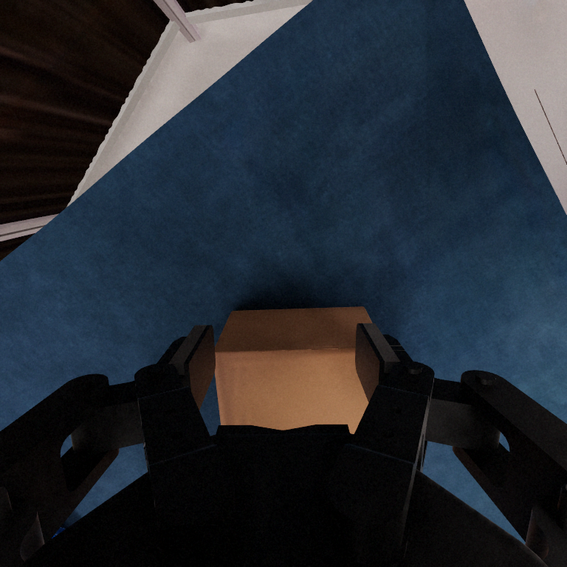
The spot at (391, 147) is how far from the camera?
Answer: 8.2 inches
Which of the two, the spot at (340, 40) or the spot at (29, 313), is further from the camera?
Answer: The spot at (29, 313)
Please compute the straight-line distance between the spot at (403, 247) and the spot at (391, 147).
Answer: 2.4 inches
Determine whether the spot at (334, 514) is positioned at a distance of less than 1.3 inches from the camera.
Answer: No
